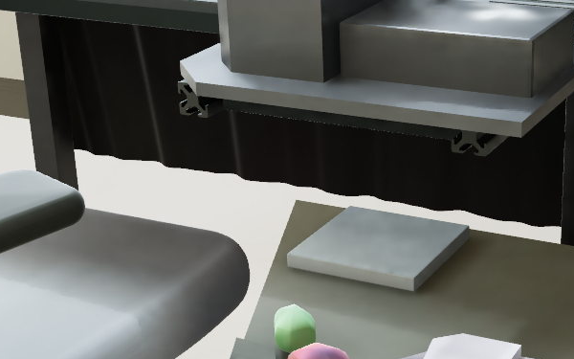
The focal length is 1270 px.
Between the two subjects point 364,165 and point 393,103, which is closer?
point 393,103

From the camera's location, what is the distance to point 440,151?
6.104 feet

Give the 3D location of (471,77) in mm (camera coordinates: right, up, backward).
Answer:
(98, 55, -677)

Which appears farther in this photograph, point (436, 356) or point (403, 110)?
point (436, 356)

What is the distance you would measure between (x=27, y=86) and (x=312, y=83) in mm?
1493

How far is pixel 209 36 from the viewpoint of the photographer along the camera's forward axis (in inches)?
79.35

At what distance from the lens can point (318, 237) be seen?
1.02 meters

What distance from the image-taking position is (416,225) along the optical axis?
3.411 ft

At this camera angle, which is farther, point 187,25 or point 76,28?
point 76,28

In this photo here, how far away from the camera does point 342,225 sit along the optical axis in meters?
1.05

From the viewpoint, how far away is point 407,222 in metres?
1.05

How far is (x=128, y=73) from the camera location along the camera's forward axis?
6.953 ft

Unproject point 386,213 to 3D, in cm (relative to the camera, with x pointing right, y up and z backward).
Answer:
(8.4, -2.9, -106.6)

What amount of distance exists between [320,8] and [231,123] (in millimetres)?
1360

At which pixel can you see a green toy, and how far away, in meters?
(293,324), 0.856 meters

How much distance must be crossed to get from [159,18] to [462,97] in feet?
1.47

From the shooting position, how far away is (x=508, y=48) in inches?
26.04

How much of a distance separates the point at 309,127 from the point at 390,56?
1.28 metres

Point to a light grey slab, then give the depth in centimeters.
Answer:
(384,234), 102.6 centimeters
